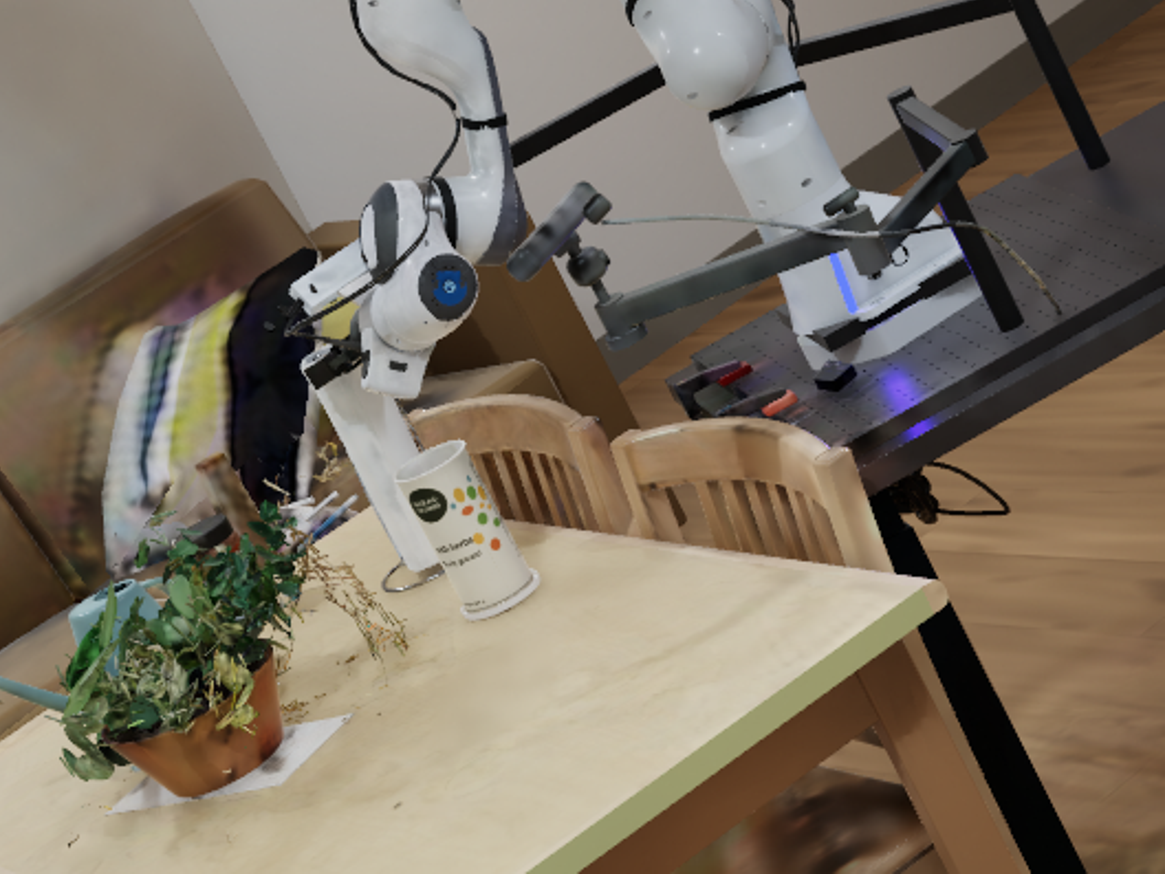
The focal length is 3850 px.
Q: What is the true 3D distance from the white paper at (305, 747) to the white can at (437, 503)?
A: Approximately 0.30 m.
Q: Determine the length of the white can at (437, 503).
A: Somewhere around 0.19 m.
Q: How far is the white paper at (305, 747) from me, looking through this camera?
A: I'd say 4.11 m.
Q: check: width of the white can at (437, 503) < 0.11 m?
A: yes
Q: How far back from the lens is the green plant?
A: Its depth is about 4.08 m.
